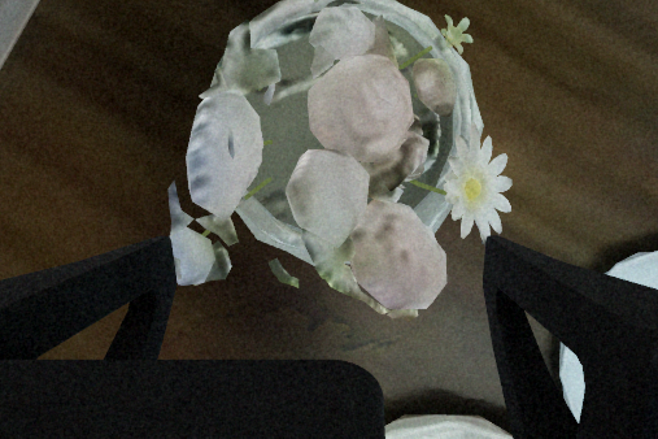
Q1. Left or right of the gripper: the white pot at (387,117)?
A1. right

Q2. From fingertips to point (622,247), what's the distance? Give it in millimeters. Digits only.
A2. 195

Q3. From the jaws, how far left or right is point (194,344)? Give it in millimeters. Digits only. Count right as positive.
A3. -72

Q4. Determine the axial distance between the fingertips and the white pot at (387,117). Give it in millimeters. Digits only.
A4. 41

Q5. Work out how the tool tip must move in its own frame to touch point (347,161). Give it in millimeters. Digits only. Use signs: + is right and up and forward.
A5. [4, 13, 30]

Q6. How far is it, along the gripper's heading, from the fingertips to point (194,344)? Give it in millimeters. Digits only.
A6. 107

